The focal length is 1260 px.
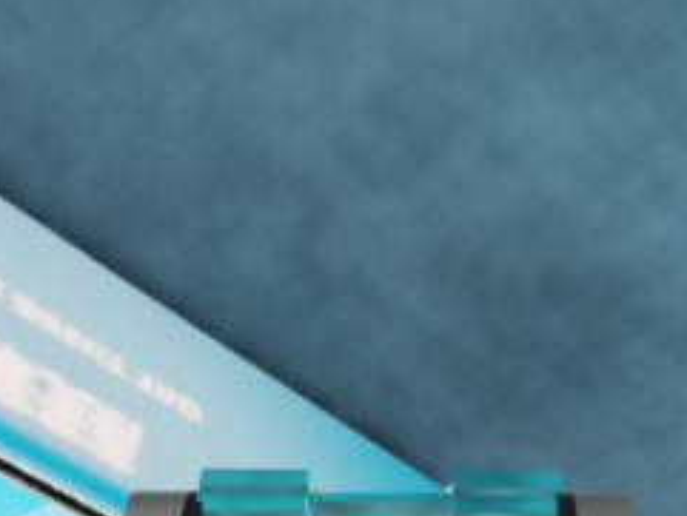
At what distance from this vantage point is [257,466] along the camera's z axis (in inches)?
8.14

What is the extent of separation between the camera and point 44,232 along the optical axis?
0.205 metres

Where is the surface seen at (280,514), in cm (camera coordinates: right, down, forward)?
(-0.5, 2.2, 11.0)

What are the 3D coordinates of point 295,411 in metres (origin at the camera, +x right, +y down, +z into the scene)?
(-0.008, 0.027, 0.223)

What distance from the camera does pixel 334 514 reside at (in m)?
0.111

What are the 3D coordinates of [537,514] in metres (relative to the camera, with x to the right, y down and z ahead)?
(0.017, 0.022, 0.108)

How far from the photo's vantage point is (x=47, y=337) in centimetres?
19.1

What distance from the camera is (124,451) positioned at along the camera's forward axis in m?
0.188

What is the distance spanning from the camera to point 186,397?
0.205 metres

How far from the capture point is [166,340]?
0.691 feet

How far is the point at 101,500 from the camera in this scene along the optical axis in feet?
0.585

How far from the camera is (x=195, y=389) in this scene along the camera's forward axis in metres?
0.208
